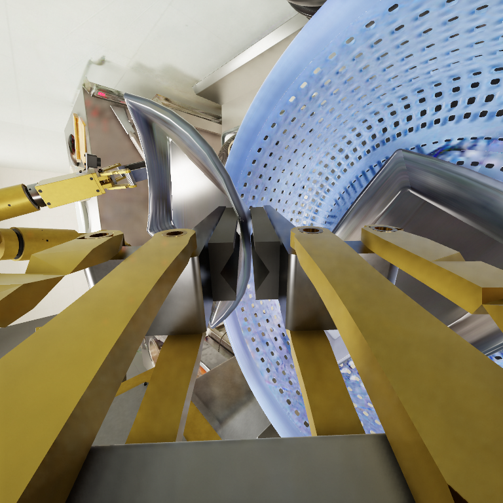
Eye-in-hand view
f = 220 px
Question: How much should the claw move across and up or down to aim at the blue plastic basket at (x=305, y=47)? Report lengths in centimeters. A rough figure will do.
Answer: 4 cm to the right and 11 cm up

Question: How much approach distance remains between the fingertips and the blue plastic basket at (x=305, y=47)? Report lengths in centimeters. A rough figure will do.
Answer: ~7 cm

